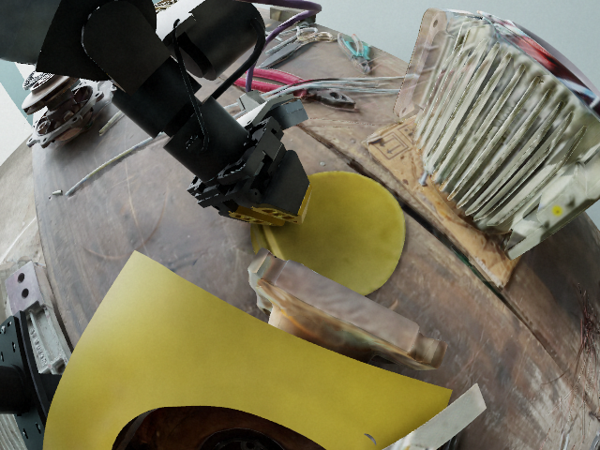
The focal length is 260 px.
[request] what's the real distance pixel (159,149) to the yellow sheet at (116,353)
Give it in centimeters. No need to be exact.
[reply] About 31cm.
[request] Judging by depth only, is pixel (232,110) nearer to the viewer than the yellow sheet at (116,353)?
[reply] No
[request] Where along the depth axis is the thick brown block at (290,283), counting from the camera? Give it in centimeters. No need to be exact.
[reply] About 13cm from the camera.
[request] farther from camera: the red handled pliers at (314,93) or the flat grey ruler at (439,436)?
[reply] I'd go with the red handled pliers.
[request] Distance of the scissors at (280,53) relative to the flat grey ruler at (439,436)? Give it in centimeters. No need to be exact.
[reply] Roughly 60cm in a straight line.
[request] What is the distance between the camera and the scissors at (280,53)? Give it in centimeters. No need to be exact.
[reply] I'd estimate 46cm.
